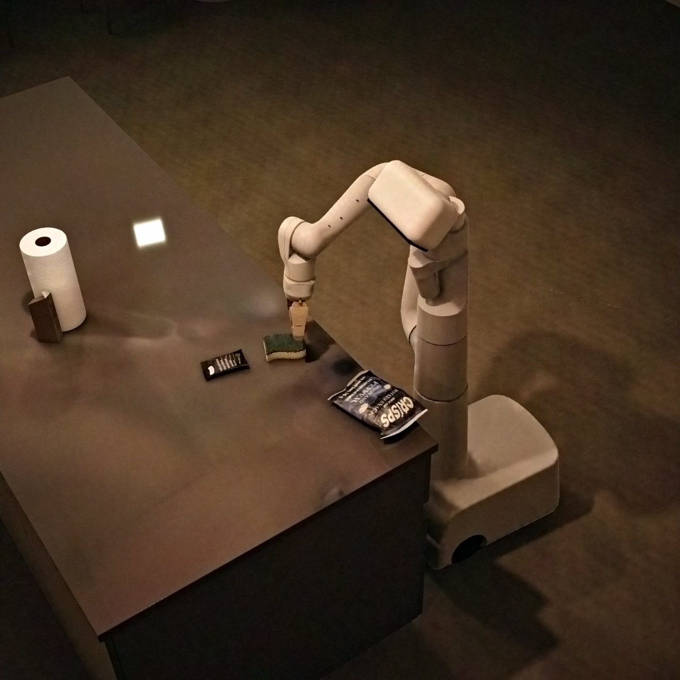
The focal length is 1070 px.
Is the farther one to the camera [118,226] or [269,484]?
[118,226]

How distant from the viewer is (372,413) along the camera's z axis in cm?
265.4

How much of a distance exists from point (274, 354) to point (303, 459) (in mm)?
358

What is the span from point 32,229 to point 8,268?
0.615 ft

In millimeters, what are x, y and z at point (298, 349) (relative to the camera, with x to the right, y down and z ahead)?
(-109, 25, 2831)

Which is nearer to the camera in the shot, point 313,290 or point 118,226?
point 313,290

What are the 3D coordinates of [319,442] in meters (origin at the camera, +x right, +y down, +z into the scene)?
(-0.051, 0.253, 2.632)

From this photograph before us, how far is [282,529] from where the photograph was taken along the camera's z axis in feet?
8.019

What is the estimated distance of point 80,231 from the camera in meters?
3.267

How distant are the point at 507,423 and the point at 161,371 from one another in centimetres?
119.2

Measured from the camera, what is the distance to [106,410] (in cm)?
272.6

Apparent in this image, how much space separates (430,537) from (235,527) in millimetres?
981

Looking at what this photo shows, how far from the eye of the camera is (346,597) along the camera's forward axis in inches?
111.46

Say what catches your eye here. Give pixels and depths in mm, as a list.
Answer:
- snack bar (234, 362): 2820 mm
- blue potato chips bag (397, 408): 2657 mm

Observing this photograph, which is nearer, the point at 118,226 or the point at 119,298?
the point at 119,298

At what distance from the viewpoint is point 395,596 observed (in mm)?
2996

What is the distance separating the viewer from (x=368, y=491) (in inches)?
101.72

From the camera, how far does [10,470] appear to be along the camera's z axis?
2.590 meters
